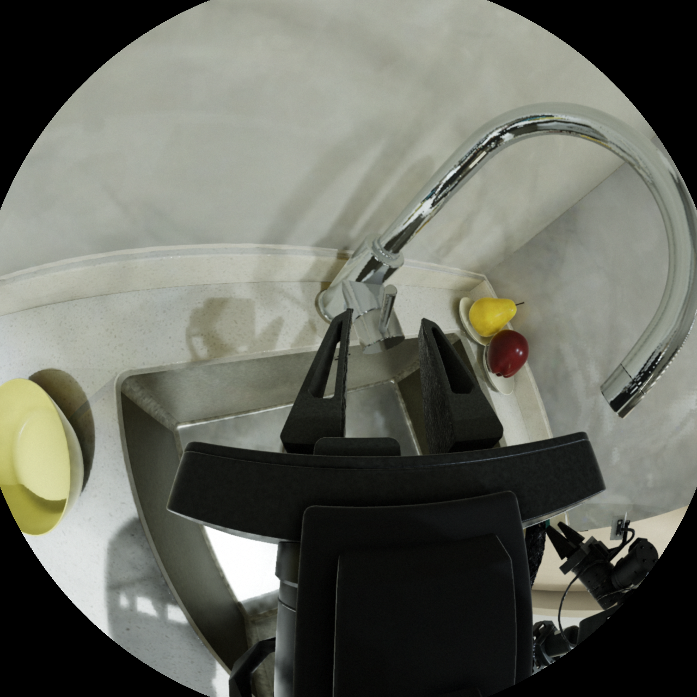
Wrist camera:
Question: need distance point (304, 422) to the faucet at (373, 336)
Use inches. Number only.
Answer: 7

Question: Could you figure out which of the faucet at (373, 336) and point (293, 399) is farther away?
Answer: point (293, 399)

Question: Need depth of the dark red fruit at (499, 356) from the camera. Use inches. Number only.
Answer: 15

Question: Point (283, 358) and the yellow pear at (485, 312): which is further from the camera?
Answer: yellow pear at (485, 312)

